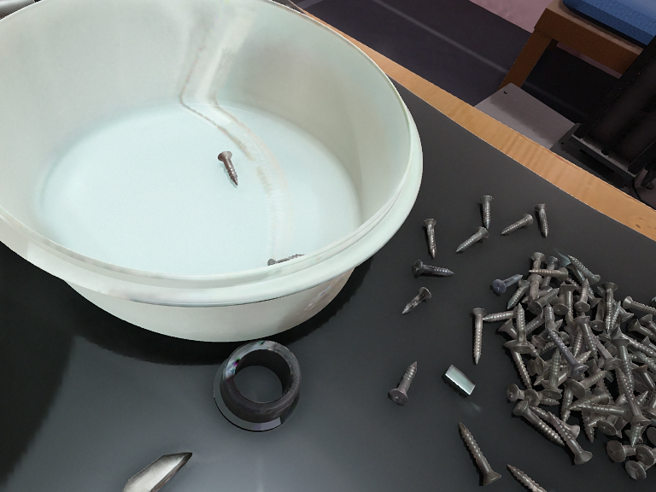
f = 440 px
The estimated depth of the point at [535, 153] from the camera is 28.4 centimeters.
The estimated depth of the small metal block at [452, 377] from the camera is 15.7 centimeters.
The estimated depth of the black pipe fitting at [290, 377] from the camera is 13.3 centimeters.
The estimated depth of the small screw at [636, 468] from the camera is 15.3 centimeters.
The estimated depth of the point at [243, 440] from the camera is 13.3 centimeters.
